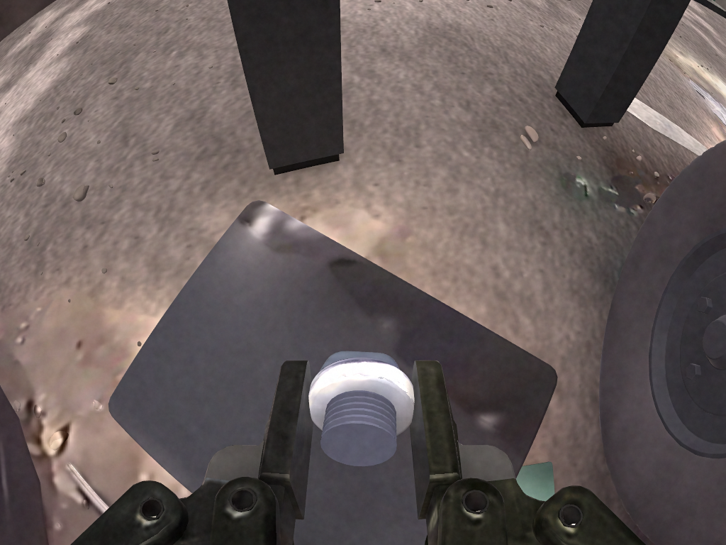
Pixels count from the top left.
**For this image, determine the depth of the surface at (525, 229).**
About 19.7 inches

**The oil filler plug located at (340, 404) to the surface at (463, 328), how far?**
About 6.0 inches

**What's the depth to the oil filler plug located at (340, 404)?**
About 3.5 inches

**The surface at (463, 328) and the surface at (476, 263): which one is nearer to the camera?**
The surface at (463, 328)

**Quick one: depth of the surface at (287, 211)?**
About 20.0 inches

**From where this photo was taken, how far away is the surface at (97, 328)?**
About 16.7 inches

**How much distance separates the camera from the surface at (639, 288)?**
About 14.0 inches

